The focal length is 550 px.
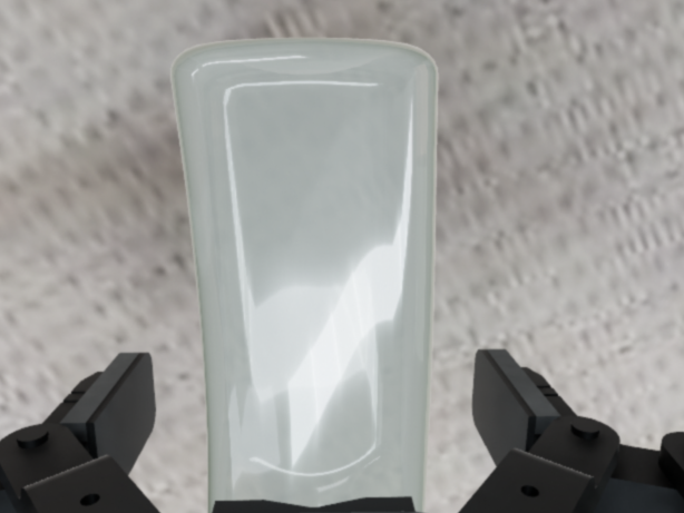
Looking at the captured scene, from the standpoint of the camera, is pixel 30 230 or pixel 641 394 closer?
pixel 30 230

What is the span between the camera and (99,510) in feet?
0.242

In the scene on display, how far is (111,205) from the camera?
0.170 m

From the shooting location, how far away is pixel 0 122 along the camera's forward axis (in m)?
0.162

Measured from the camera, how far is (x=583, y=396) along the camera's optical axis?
19.3 cm

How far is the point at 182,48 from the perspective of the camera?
160 millimetres

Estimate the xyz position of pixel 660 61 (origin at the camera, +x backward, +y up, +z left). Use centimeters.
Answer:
(-16.7, 5.9, -9.7)

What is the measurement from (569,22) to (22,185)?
171mm

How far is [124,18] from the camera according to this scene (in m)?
0.157

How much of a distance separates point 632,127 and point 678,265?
5.0 cm

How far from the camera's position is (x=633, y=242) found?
0.181 meters

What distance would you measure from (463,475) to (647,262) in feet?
0.321

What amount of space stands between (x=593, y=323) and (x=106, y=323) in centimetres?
16.2

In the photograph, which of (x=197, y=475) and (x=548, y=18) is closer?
(x=548, y=18)

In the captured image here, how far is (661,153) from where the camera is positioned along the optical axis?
0.571 ft

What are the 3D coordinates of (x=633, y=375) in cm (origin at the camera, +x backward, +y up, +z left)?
(-19.2, -4.2, -10.2)

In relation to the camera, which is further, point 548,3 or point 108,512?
point 548,3

